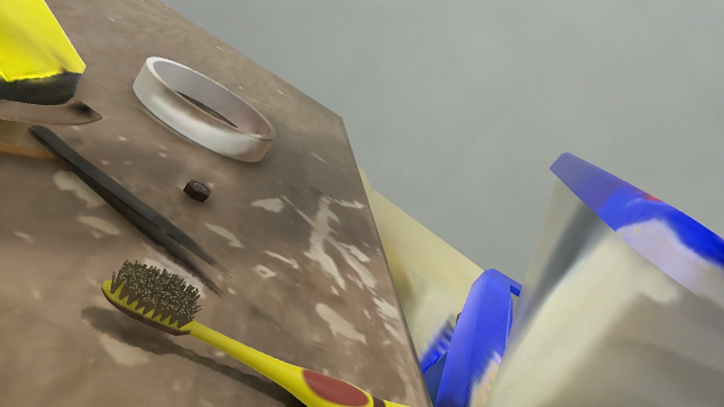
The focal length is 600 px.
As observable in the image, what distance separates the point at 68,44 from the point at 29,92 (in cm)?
8.7

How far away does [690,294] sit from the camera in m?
0.256

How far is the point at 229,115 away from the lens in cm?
43.3

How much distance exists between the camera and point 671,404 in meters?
0.262

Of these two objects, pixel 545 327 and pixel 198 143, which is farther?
pixel 198 143

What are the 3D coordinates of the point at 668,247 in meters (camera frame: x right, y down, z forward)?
(0.126, 0.018, 0.248)

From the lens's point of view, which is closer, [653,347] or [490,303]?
[653,347]

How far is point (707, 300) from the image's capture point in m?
0.243

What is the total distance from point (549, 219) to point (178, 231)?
396 millimetres

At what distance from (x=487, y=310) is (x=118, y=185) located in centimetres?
31.7

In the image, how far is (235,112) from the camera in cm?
43.2

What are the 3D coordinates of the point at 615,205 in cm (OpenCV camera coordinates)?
(13.4, 0.1, 31.8)

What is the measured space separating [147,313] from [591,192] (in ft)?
0.965

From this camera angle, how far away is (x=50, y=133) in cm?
24.7

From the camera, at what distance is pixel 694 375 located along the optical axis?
0.857 ft

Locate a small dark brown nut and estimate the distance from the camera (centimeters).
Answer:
(190,190), 27.9 centimeters

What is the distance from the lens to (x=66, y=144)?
247mm

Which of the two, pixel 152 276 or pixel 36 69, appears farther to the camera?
pixel 36 69
